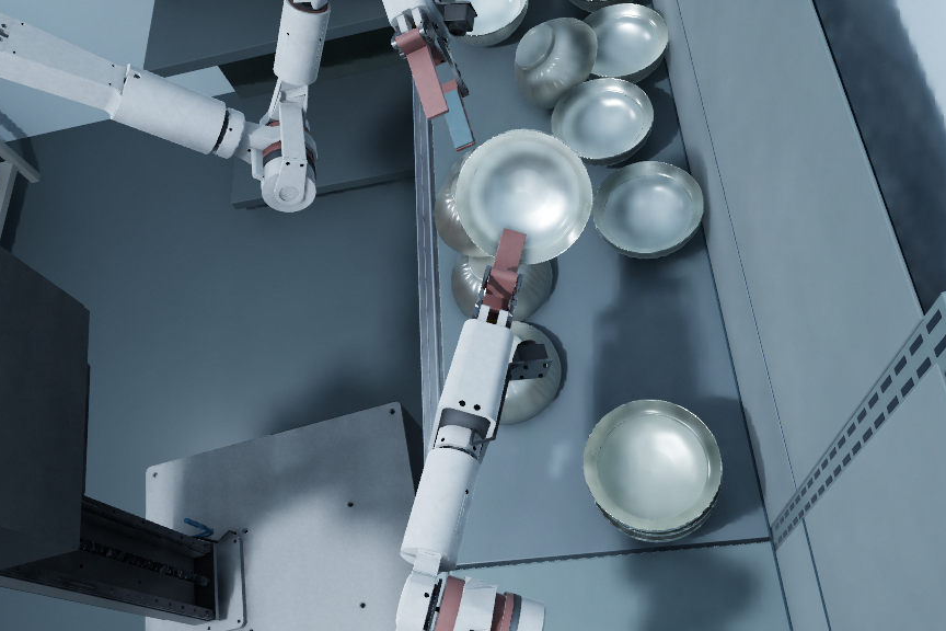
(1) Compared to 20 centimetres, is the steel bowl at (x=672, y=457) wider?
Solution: no
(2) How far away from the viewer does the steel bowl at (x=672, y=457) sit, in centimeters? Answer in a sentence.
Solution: That's 72.8 centimetres.
